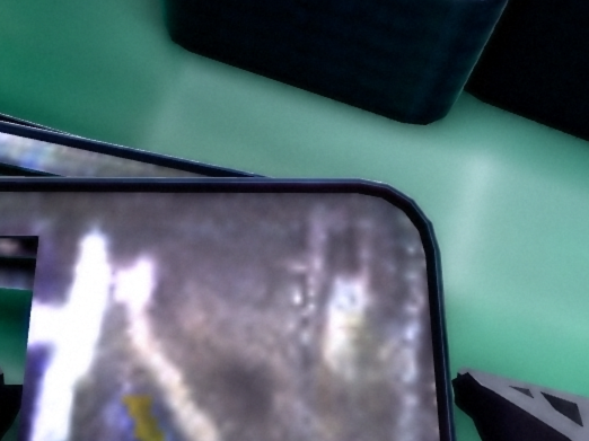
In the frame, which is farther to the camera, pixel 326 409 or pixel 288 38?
pixel 288 38

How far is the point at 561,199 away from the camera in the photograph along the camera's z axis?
168 mm

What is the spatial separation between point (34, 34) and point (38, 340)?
0.11 m

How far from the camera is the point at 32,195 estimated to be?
0.10 meters

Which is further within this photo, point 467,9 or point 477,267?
point 477,267

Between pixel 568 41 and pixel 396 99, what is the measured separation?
0.128 ft

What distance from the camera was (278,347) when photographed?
9.2 centimetres

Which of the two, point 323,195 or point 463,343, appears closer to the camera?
point 323,195

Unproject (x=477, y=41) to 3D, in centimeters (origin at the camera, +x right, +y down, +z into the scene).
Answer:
(3.8, -3.8, 14.4)

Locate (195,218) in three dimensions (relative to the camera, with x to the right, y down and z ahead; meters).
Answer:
(-0.014, 0.000, 0.097)

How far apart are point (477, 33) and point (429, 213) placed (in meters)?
0.04

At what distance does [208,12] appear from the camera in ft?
0.52

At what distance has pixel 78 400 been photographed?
8.9cm

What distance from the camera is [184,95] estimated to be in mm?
172

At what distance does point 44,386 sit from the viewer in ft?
0.29

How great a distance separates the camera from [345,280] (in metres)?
0.10
